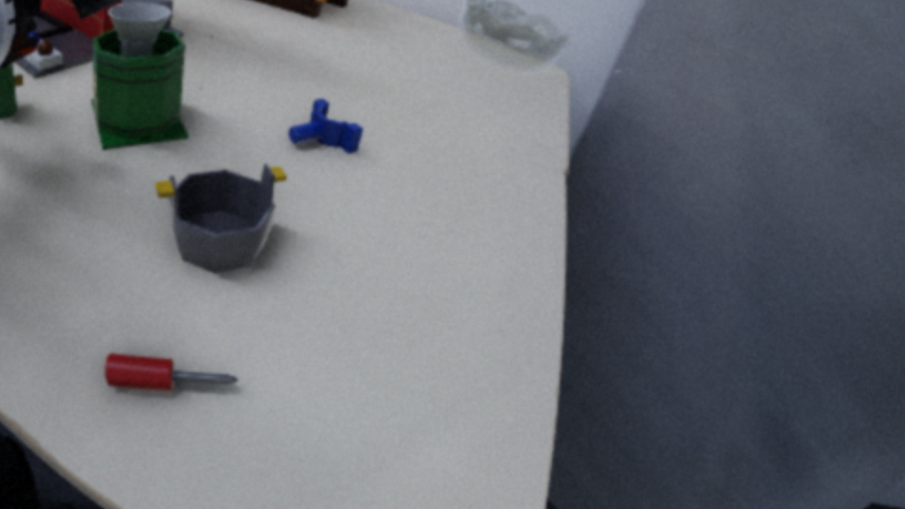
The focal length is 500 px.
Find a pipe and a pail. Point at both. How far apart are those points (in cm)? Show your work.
Pipe: pixel (6, 101), depth ≈ 28.3 cm
Pail: pixel (222, 223), depth ≈ 26.5 cm
Difference in the image plane ≈ 20.0 cm
Depth difference = 28.3 - 26.5 = 1.8 cm
Distance = sqrt(difference in the image plane^2 + depth difference^2) = sqrt(20.0^2 + 1.8^2) = 20.1 cm
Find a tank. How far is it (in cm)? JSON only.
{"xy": [129, 84], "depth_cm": 28.4}
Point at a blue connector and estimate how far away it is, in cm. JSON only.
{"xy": [346, 141], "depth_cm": 36.5}
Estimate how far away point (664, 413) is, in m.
0.68
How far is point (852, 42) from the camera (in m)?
0.40
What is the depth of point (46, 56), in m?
0.35
